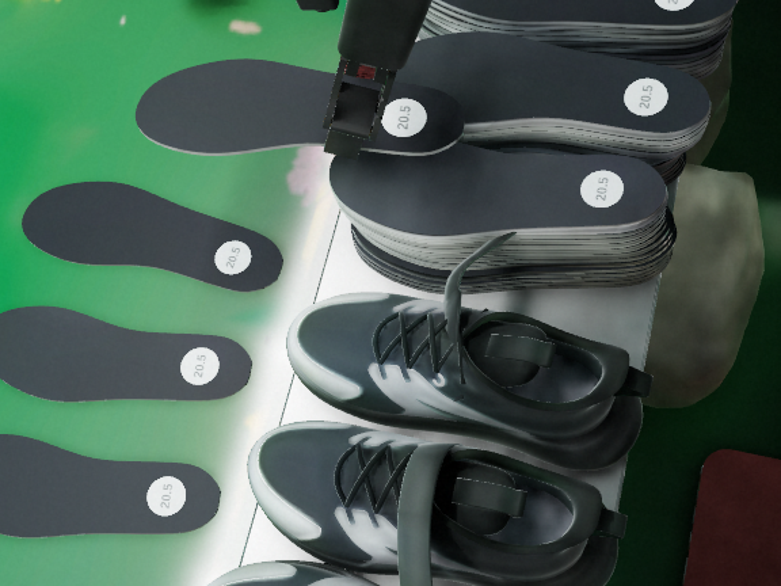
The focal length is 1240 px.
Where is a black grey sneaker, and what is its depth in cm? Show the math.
Position in the image: (396, 372)
Edges: (325, 299), (653, 377)
Span in the image = √((653 − 325)² + (377 − 299)²) = 337 px
Real span ≈ 23.1 cm
Depth = focal length × real span ÷ span in the image = 1240 × 23.1 ÷ 337 = 85.0 cm
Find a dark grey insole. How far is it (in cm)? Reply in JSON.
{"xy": [33, 362], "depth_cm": 97.0}
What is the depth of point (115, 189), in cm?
101.7
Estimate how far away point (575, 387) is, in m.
0.834
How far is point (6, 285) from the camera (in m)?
1.005
